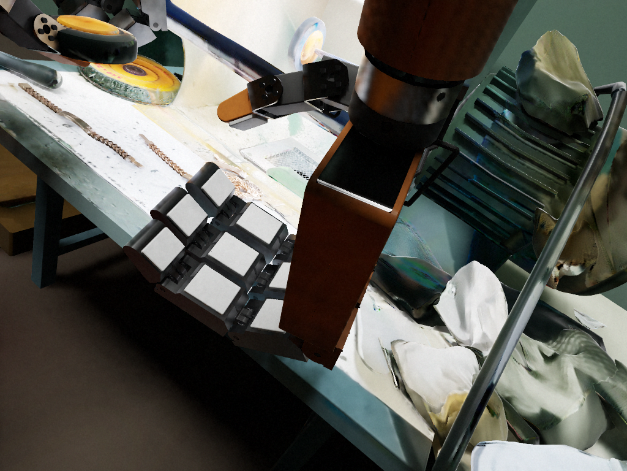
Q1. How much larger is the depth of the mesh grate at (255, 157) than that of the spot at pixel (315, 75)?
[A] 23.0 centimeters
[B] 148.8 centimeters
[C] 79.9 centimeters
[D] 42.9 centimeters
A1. D

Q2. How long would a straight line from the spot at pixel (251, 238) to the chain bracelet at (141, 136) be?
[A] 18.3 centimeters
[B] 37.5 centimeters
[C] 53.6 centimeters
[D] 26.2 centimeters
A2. D

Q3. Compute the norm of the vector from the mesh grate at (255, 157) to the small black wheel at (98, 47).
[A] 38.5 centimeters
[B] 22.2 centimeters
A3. A

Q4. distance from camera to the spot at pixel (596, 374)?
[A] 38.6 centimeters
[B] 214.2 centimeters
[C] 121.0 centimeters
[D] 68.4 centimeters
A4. A

